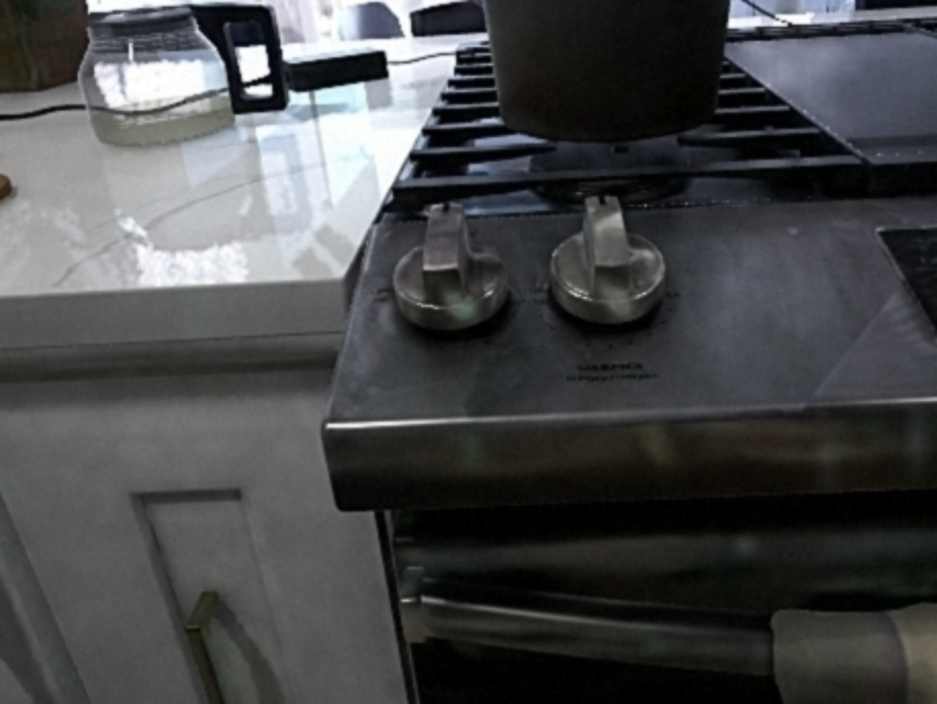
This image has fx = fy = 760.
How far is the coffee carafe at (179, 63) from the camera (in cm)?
61.0
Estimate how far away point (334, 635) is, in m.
0.49
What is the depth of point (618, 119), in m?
0.45
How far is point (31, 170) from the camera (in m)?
0.59
